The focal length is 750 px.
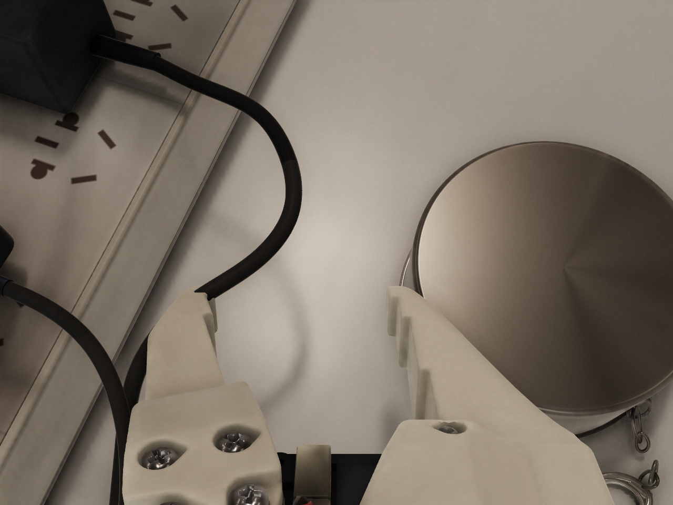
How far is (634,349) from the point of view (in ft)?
0.608

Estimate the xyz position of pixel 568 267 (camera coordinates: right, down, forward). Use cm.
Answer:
(6.0, 0.4, 19.4)

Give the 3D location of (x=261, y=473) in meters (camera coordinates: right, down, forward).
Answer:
(-0.010, 0.028, 0.095)

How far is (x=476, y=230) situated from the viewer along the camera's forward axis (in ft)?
0.648

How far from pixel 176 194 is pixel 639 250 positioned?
0.421 ft

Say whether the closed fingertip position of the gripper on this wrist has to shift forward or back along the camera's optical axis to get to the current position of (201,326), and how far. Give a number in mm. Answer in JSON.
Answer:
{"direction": "back", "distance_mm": 26}

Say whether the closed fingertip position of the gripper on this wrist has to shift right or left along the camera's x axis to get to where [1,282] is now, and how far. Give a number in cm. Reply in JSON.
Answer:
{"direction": "left", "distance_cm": 6.1}

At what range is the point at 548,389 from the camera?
0.181m

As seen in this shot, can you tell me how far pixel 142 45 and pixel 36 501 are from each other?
127 mm

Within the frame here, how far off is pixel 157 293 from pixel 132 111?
55mm

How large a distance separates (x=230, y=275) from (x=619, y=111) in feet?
0.507

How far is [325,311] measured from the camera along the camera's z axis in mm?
223

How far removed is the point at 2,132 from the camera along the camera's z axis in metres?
0.201

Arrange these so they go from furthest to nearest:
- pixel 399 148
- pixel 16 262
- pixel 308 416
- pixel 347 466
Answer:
pixel 399 148
pixel 308 416
pixel 16 262
pixel 347 466

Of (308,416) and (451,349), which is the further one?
(308,416)

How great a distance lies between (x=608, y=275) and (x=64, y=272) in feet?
0.451

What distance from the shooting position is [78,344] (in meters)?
0.187

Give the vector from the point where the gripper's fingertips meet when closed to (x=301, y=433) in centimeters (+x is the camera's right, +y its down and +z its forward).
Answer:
(-0.5, 4.1, 3.1)

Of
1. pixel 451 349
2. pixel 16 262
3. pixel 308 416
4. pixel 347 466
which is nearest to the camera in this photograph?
pixel 347 466

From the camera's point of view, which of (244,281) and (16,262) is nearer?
(16,262)

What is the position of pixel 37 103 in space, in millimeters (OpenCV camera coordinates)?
(-80, -40, 202)

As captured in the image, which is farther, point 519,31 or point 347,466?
point 519,31

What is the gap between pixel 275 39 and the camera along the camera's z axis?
10.18 inches

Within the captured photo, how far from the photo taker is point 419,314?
15.7 cm

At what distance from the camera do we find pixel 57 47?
185 mm

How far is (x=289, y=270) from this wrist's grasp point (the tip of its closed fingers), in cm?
5.1

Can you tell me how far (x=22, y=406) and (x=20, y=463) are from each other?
0.050 feet
